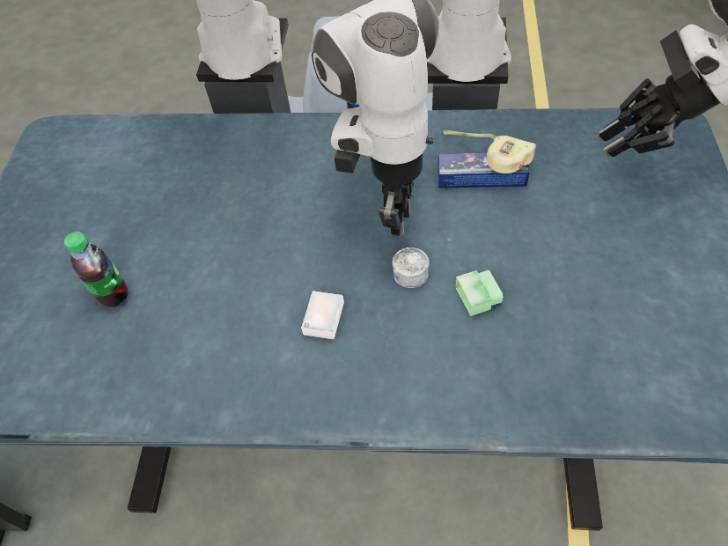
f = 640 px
distance the dark blue long box at 476,173 and the yellow tape measure at 507,157
roughly 62 mm
From where the camera is, is the spot at pixel 283,167 the more distant one compared to the soda bottle at 87,260? Answer yes or no.
yes
I need to know if the white small box at 321,305 is closer than 400 mm to the camera. Answer yes or no.
no
